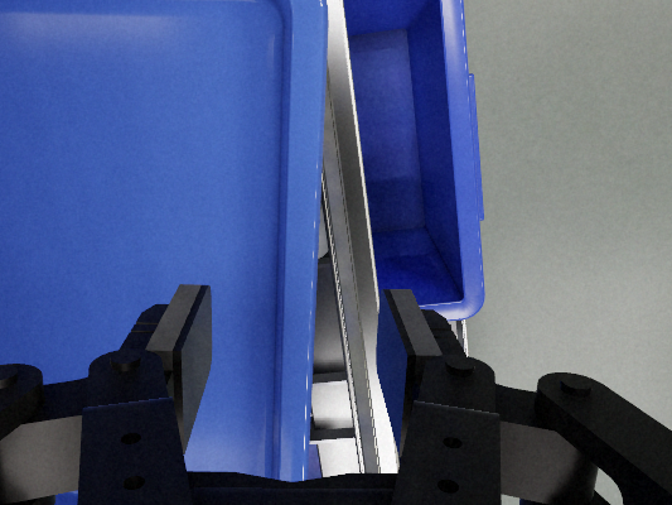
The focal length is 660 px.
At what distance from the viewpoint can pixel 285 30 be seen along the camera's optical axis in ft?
0.828

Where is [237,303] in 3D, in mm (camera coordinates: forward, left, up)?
(300, 45, -23)

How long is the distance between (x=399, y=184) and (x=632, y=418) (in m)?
0.744

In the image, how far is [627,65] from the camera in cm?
91.9

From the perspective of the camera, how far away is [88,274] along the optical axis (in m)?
0.317

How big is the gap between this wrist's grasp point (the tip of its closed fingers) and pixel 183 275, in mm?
162

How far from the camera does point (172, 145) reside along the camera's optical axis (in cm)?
28.6

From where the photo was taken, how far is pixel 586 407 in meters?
0.105

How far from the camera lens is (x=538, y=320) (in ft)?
3.458

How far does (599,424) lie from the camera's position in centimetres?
10.0

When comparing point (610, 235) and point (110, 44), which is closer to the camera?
point (110, 44)

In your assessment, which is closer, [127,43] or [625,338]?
[127,43]

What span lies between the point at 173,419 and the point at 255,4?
0.687 feet

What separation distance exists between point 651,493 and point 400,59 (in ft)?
2.481

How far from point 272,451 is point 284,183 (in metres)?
0.136

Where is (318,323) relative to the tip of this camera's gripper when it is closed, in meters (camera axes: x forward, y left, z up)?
(0.207, 0.000, -0.020)

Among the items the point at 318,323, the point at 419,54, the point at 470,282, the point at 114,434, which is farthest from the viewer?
the point at 419,54

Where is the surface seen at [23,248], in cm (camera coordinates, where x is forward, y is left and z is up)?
(32.3, 15.5, 0.2)

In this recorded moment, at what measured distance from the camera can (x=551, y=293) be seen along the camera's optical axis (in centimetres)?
103.7

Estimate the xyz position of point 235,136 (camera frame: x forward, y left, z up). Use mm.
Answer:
(277, 43, 49)

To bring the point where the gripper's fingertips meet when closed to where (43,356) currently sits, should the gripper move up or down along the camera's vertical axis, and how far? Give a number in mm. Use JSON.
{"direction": "down", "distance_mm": 35}

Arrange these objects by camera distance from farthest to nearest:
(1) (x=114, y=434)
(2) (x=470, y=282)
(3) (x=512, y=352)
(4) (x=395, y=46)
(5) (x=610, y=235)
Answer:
1. (3) (x=512, y=352)
2. (5) (x=610, y=235)
3. (4) (x=395, y=46)
4. (2) (x=470, y=282)
5. (1) (x=114, y=434)

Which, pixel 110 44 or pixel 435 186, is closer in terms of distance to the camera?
pixel 110 44

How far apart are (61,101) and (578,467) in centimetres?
26.8

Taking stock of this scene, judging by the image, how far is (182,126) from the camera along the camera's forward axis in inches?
11.11

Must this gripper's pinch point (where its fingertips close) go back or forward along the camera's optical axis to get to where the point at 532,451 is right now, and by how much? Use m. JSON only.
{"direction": "back", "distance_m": 0.045}

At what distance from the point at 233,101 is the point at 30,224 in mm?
125
